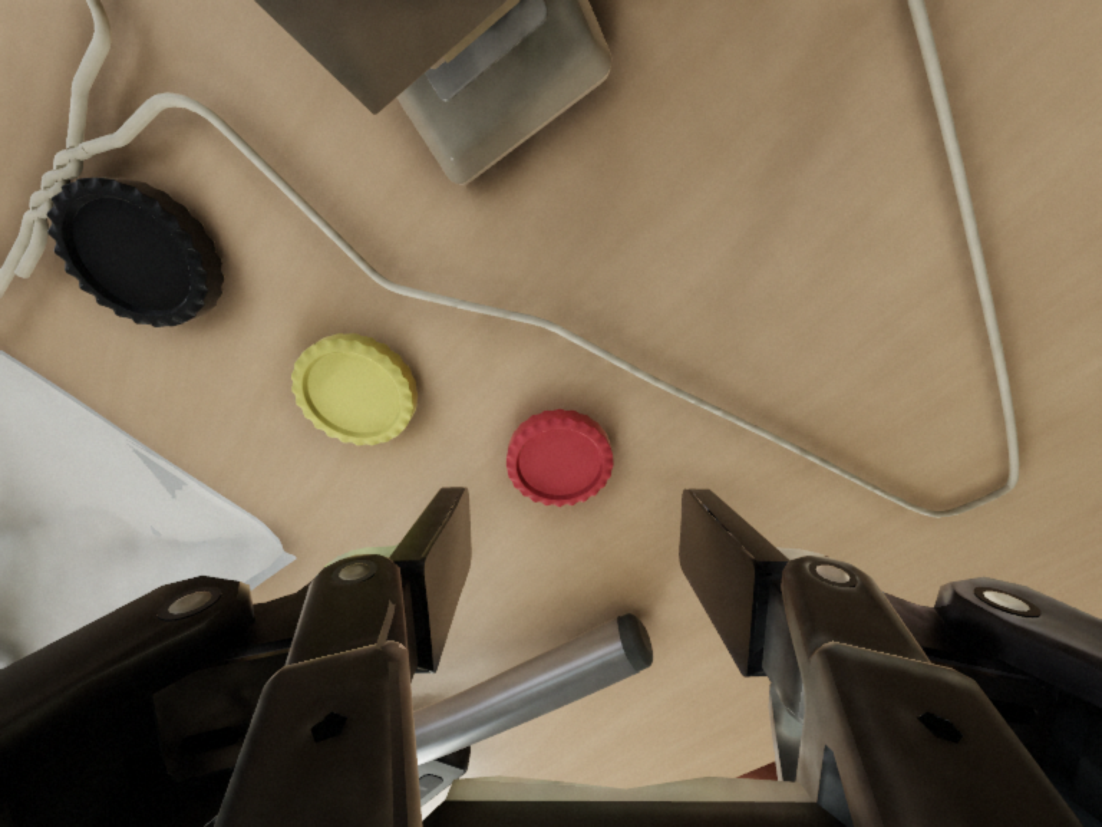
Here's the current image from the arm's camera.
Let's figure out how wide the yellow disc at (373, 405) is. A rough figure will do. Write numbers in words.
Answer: three centimetres
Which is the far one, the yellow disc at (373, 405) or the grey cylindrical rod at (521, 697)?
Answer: the grey cylindrical rod
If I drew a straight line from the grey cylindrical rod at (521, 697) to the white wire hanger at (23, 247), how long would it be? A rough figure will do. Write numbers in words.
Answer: nineteen centimetres
